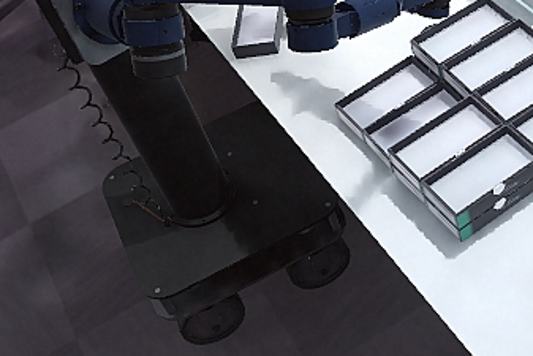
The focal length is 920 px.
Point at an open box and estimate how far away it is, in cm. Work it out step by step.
Location: (370, 95)
Endpoints: (347, 125), (422, 64)
Span in pixels = √((422 − 347)² + (125 − 64)²) = 97 px
Real span ≈ 20.8 cm
Depth = focal length × real span / span in pixels = 920 × 20.8 / 97 = 197.3 cm
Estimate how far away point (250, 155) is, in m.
2.404
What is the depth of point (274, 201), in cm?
228.9
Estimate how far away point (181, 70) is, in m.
1.475
